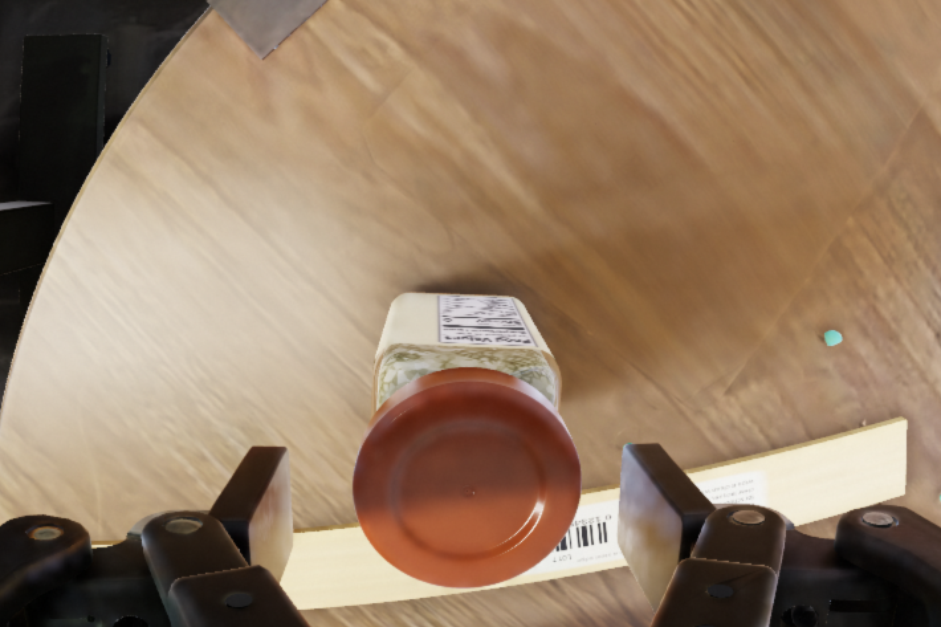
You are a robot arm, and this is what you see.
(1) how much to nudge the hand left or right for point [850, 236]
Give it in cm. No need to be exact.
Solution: 14 right
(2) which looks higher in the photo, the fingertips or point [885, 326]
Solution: point [885, 326]
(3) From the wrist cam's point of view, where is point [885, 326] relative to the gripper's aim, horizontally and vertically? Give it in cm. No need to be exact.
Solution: 16 right, 1 up
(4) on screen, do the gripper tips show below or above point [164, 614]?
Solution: above
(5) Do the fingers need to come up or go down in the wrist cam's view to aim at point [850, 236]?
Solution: up
